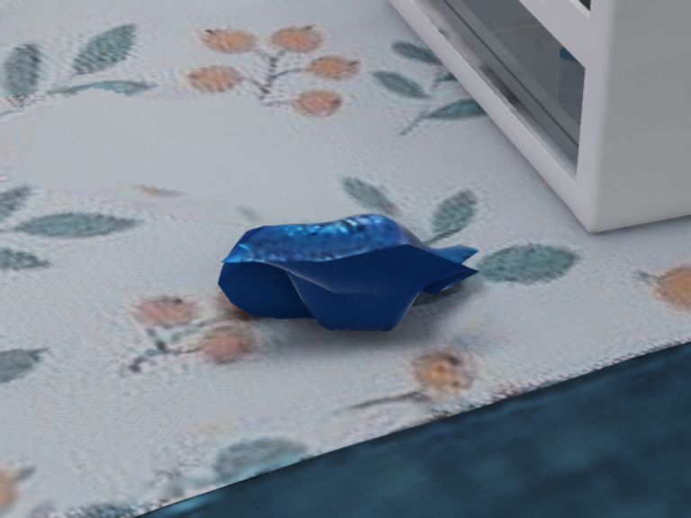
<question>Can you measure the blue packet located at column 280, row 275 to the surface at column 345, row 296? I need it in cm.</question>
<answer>2.2</answer>
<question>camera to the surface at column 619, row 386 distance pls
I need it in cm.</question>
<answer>68.6</answer>
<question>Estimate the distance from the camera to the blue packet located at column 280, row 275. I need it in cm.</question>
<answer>70.1</answer>
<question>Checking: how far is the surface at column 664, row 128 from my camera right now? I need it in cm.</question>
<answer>74.5</answer>
